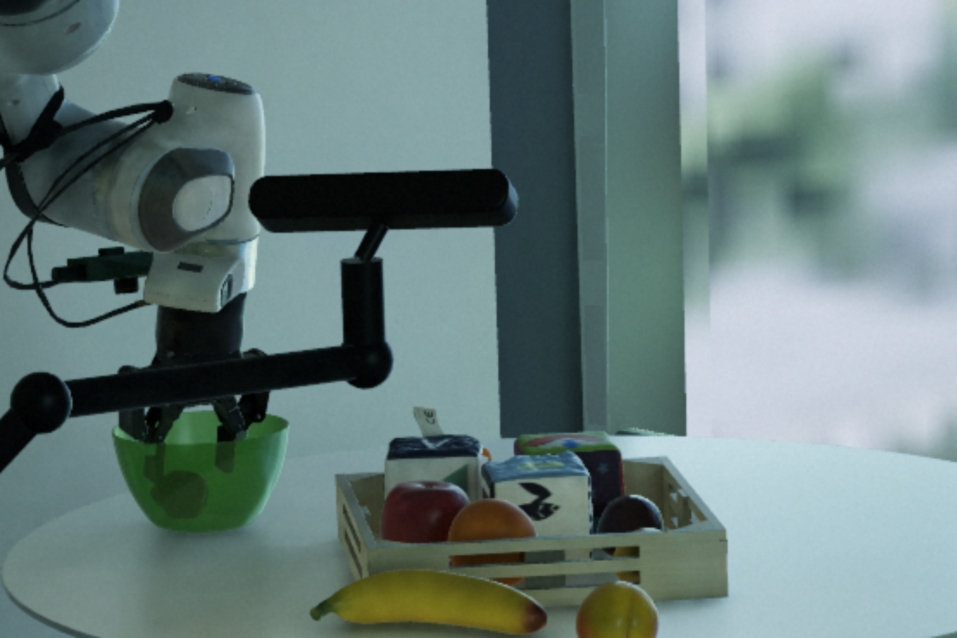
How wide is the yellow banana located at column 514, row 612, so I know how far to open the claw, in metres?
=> 0.04 metres
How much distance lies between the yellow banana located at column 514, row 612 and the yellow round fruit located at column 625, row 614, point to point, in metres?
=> 0.13 metres
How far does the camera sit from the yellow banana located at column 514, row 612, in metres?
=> 3.29 metres
